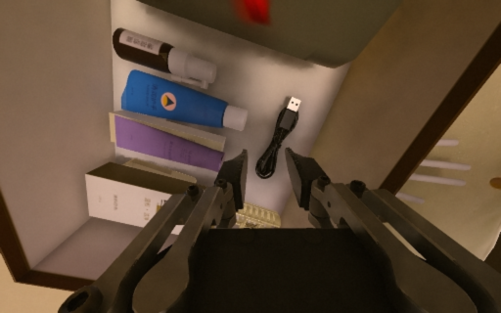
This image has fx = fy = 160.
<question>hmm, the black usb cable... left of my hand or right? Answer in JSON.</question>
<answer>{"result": "right"}</answer>
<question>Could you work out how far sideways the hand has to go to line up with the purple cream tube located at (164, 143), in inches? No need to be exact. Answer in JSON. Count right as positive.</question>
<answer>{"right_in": -4}</answer>
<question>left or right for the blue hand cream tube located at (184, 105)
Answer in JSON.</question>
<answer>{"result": "left"}</answer>
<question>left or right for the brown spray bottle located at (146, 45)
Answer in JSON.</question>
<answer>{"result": "left"}</answer>
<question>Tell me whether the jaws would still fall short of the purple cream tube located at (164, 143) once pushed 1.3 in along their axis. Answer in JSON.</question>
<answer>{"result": false}</answer>
